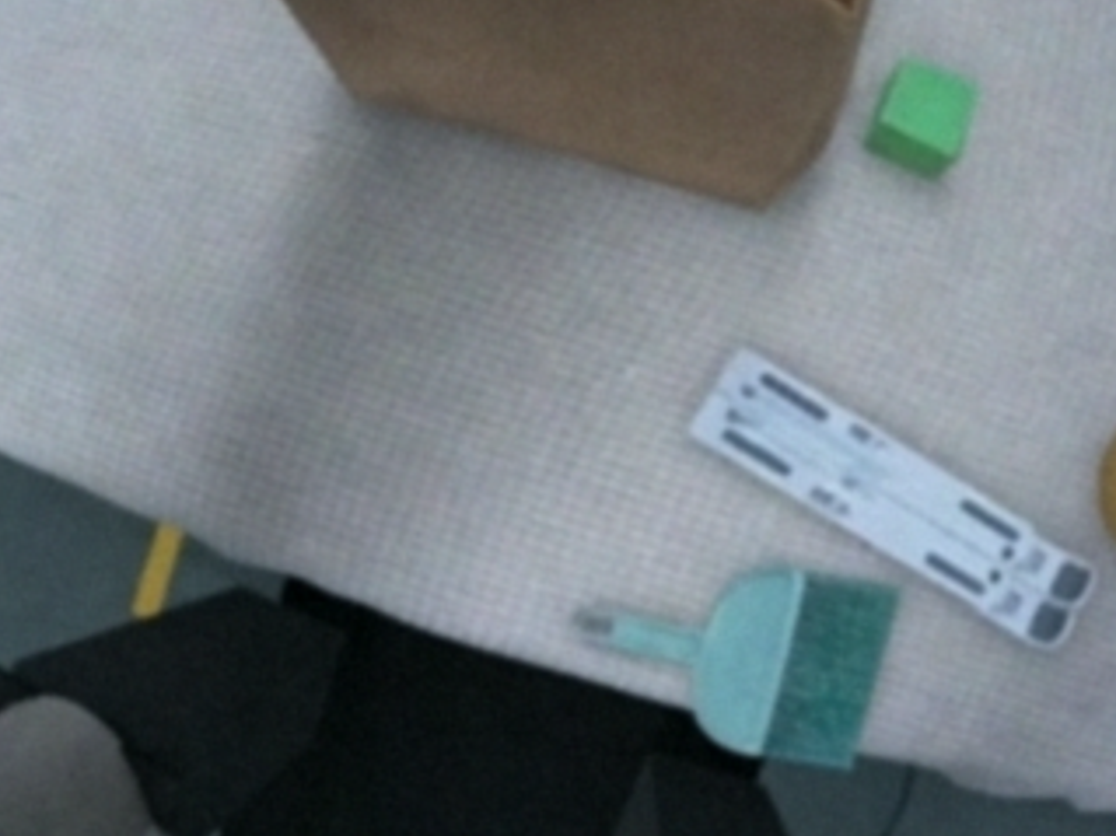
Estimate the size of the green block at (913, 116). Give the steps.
Physical size ≈ 5.8 cm
Edge pixels: (878, 102), (965, 137)
Size in the image = √((965 - 878)² + (137 - 102)²) = 94 px
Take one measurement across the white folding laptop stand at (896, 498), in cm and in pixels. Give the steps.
Physical size ≈ 6.0 cm
Edge pixels: (870, 541), (922, 458)
Size in the image = √((922 - 870)² + (541 - 458)²) = 98 px
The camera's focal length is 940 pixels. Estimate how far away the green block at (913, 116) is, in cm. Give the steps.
Depth = focal length · physical size / size in the image = 940 · 5.8 / 94 = 58.0 cm
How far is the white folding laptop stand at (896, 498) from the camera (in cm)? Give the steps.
Depth = focal length · physical size / size in the image = 940 · 6.0 / 98 = 57.6 cm
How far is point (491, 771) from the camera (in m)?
1.080
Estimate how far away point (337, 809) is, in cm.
106.5
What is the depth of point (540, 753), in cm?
108.5
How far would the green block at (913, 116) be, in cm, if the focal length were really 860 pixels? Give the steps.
Depth = focal length · physical size / size in the image = 860 · 5.8 / 94 = 53.1 cm
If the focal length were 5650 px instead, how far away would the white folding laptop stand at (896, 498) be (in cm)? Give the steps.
Depth = focal length · physical size / size in the image = 5650 · 6.0 / 98 = 345.9 cm
